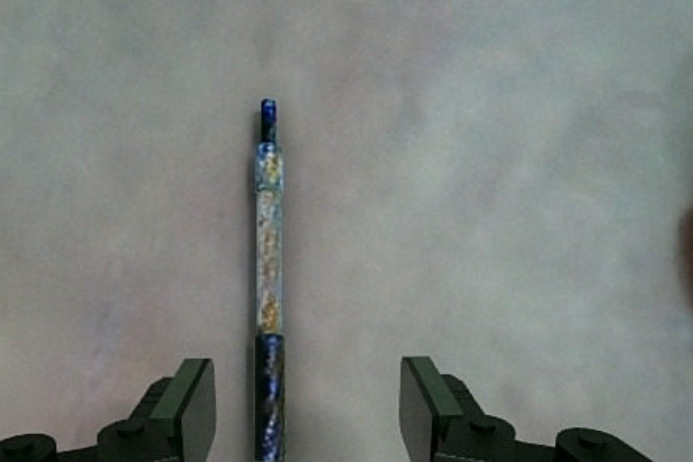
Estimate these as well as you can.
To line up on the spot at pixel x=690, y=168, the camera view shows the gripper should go up.
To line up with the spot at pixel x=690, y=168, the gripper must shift right.
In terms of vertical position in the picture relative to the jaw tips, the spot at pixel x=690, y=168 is further up.
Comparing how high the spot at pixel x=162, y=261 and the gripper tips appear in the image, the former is higher.
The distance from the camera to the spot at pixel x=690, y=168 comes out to 22.5 cm.
